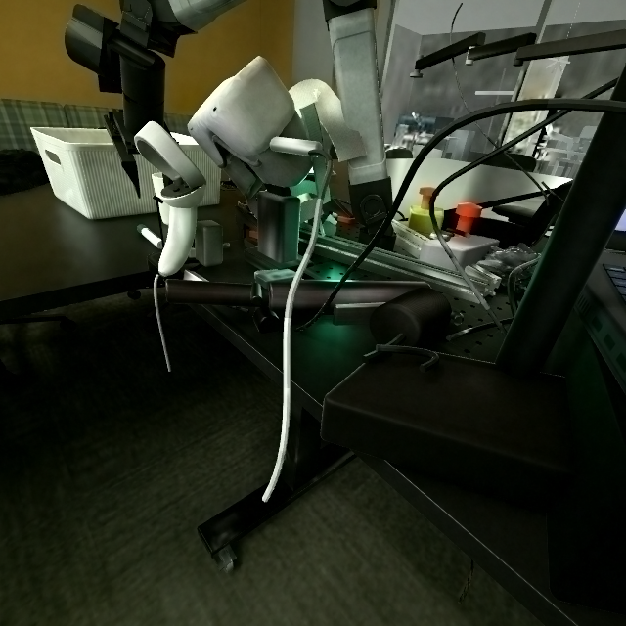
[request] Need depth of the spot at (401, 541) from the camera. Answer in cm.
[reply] 93.3 cm.
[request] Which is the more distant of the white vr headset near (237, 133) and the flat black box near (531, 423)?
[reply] The white vr headset.
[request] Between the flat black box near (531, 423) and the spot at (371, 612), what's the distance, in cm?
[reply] 84.7 cm.
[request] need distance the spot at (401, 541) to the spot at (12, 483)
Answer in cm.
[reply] 111.1 cm.
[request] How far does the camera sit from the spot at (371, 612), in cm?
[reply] 79.1 cm.
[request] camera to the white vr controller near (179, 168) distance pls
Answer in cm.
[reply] 39.0 cm.
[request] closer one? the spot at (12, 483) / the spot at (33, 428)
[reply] The spot at (12, 483).
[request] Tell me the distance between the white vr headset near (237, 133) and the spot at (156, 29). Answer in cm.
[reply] 24.6 cm.
